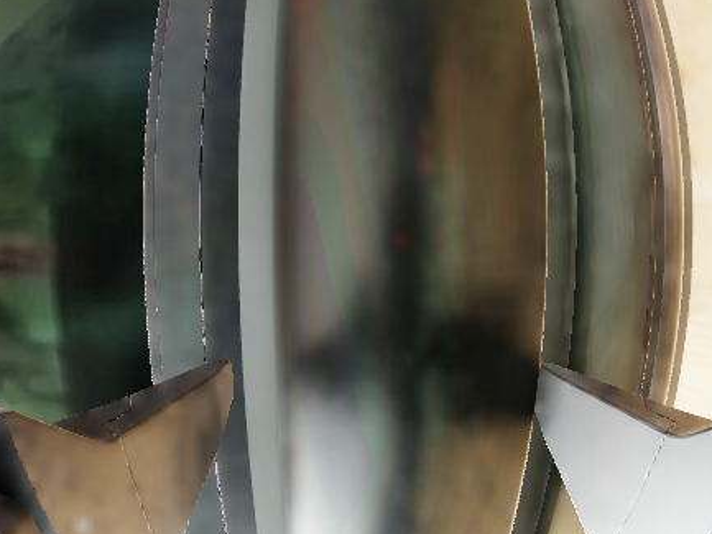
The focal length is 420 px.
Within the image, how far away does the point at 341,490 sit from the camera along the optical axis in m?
0.10

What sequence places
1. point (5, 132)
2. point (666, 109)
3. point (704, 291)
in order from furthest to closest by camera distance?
point (704, 291)
point (5, 132)
point (666, 109)

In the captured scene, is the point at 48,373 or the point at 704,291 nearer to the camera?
the point at 48,373

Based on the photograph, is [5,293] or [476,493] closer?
[476,493]

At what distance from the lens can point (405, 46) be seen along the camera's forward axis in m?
0.09

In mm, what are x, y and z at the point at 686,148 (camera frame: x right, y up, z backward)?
(144, 52, -140)

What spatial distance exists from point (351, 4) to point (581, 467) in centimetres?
12.3

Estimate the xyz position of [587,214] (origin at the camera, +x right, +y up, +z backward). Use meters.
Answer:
(0.073, 0.017, -0.119)

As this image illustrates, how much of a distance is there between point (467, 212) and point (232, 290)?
341 millimetres

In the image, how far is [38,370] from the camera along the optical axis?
343 millimetres

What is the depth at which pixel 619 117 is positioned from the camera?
0.402 ft

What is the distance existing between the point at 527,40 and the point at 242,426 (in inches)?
16.63

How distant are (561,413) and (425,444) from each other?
0.114ft

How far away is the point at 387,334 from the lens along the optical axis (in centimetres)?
9.5

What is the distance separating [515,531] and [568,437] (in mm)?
86

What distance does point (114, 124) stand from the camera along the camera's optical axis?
0.36 meters

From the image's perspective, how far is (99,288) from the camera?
36.4 centimetres

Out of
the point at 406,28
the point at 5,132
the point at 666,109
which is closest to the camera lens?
the point at 406,28

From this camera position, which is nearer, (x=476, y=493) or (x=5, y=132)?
(x=476, y=493)

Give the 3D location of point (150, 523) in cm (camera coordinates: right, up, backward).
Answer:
(-3.7, -4.7, -6.1)

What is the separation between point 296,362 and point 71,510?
2.75 inches

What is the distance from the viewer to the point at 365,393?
0.318 feet

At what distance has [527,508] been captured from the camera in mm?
136
